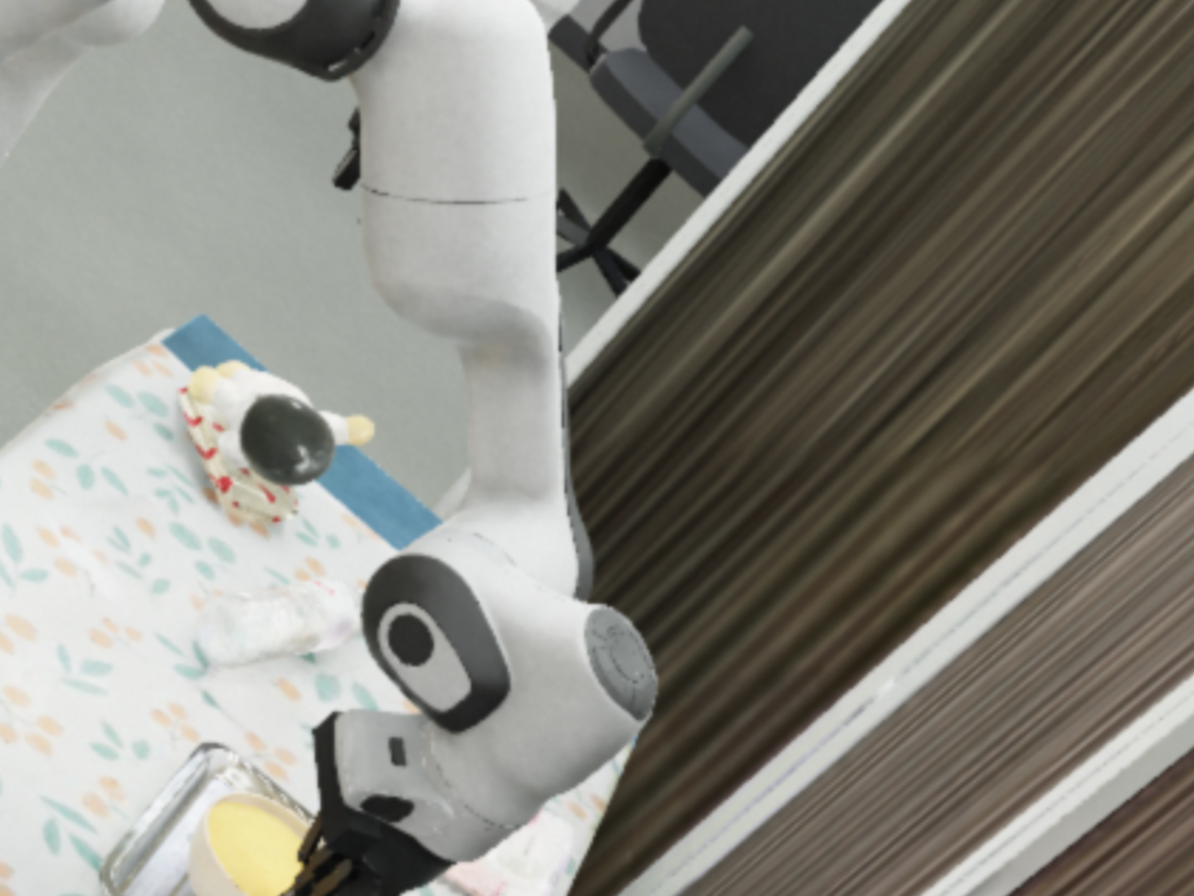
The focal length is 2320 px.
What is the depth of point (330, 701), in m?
1.95
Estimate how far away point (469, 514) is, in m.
1.44
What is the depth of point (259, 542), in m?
2.05
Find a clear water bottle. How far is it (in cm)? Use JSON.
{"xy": [307, 628], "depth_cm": 190.8}
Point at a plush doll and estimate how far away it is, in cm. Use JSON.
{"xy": [248, 401], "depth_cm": 203.9}
